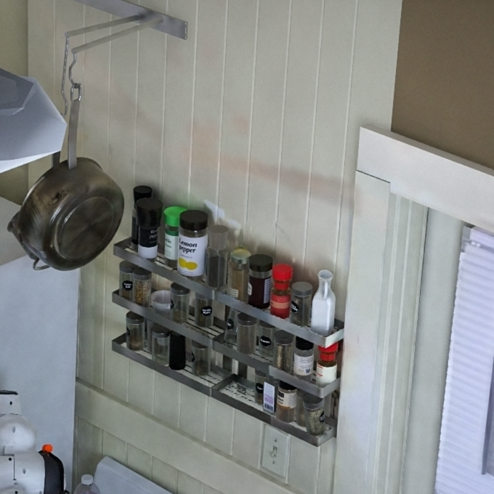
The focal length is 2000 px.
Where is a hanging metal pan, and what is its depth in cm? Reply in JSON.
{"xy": [66, 235], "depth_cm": 431.8}
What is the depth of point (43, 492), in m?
4.06
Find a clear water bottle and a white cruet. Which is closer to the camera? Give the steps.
Clear water bottle: pixel (88, 492), depth ≈ 472.9 cm
White cruet: pixel (322, 328), depth ≈ 426.9 cm
Compare the depths: 426.9 < 472.9
Answer: white cruet
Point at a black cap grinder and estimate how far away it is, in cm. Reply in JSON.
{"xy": [152, 219], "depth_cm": 448.3}
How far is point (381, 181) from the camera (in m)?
4.06
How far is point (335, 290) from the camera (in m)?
4.29
